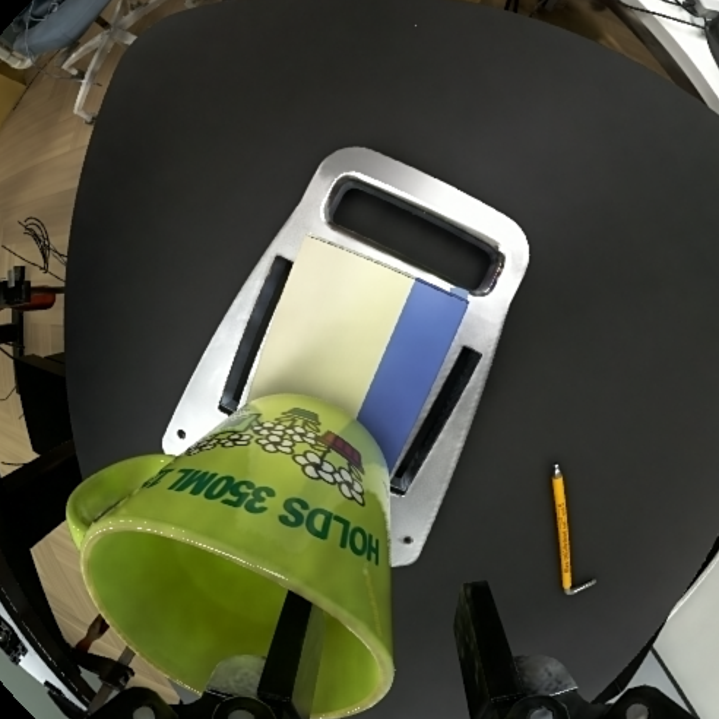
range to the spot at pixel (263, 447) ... 3.6in.
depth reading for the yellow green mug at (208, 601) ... 4.1in.
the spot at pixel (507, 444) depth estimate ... 8.3in.
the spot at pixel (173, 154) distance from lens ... 7.6in.
